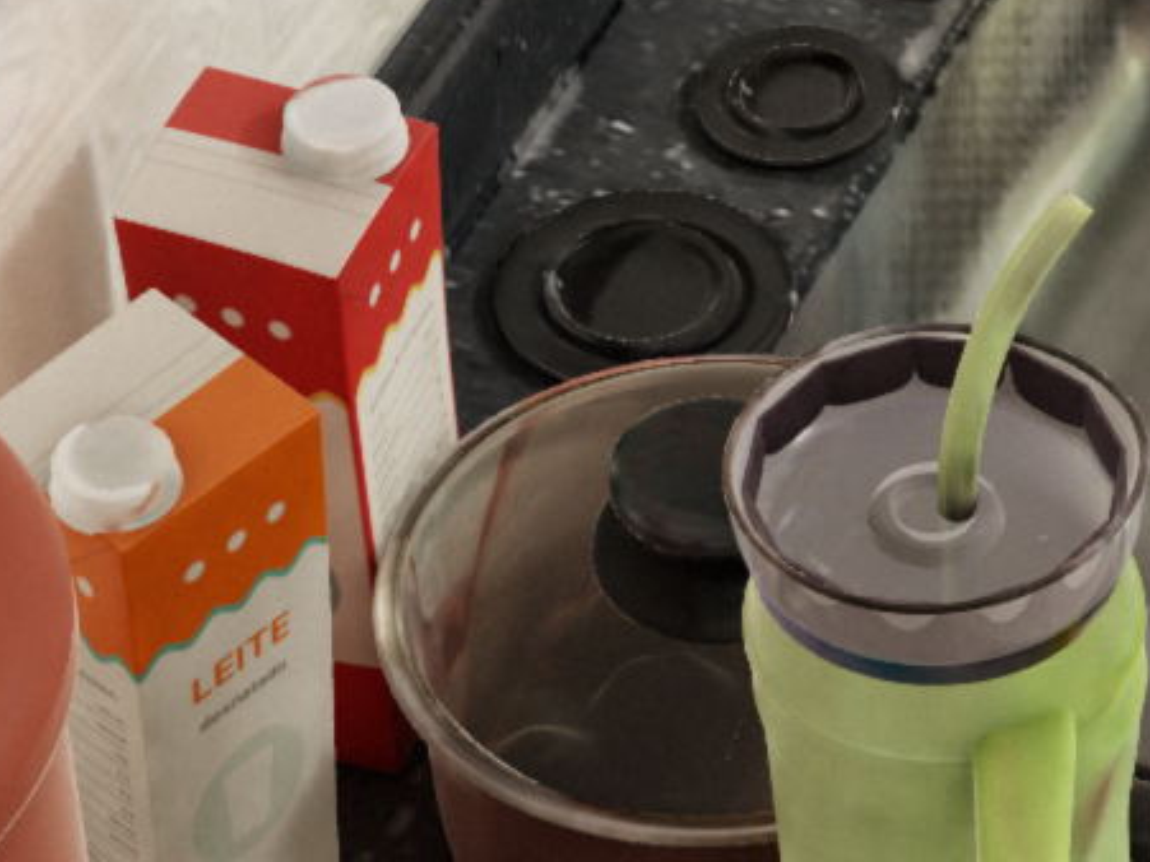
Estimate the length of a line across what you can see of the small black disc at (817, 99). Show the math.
True size ≈ 6.8 cm
Opposite edges: (691, 99), (899, 99)
Size in the image = 899 - 691 = 208 px
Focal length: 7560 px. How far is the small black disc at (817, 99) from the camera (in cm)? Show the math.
Depth = focal length × true size / size in the image = 7560 × 6.8 / 208 = 247.2 cm
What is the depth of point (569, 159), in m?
2.435
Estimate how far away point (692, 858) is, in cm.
210.8
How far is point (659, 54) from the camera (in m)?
2.471
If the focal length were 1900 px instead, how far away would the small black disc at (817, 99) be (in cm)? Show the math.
Depth = focal length × true size / size in the image = 1900 × 6.8 / 208 = 62.1 cm
